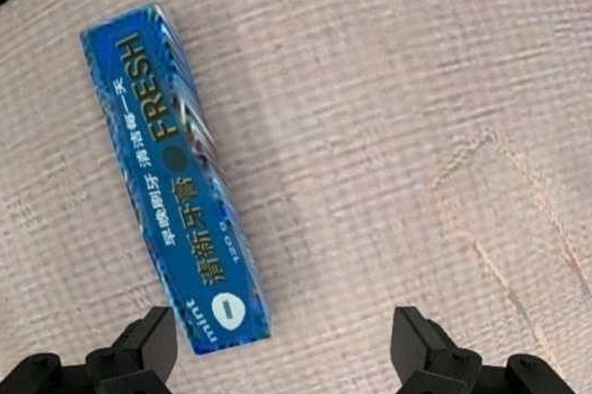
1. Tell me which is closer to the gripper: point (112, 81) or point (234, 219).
point (234, 219)
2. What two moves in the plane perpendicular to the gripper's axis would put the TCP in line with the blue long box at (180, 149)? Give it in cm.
left: 5.7, up: 6.5
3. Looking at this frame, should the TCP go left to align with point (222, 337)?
Yes
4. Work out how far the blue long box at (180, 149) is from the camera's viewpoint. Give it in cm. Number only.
22.8
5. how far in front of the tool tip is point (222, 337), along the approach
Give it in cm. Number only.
8.7
